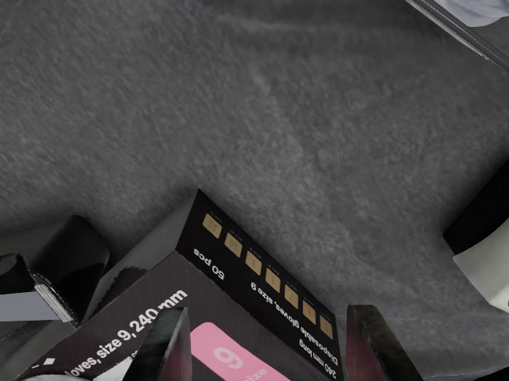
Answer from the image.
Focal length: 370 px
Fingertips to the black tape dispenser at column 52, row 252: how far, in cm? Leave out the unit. 15
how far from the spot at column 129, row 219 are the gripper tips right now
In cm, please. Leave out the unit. 17
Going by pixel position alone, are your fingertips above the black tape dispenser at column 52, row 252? no
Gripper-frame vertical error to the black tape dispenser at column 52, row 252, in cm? down: 1
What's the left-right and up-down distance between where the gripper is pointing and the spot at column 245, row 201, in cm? left: 1, up: 1
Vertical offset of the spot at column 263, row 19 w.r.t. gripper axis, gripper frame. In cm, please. up: 10
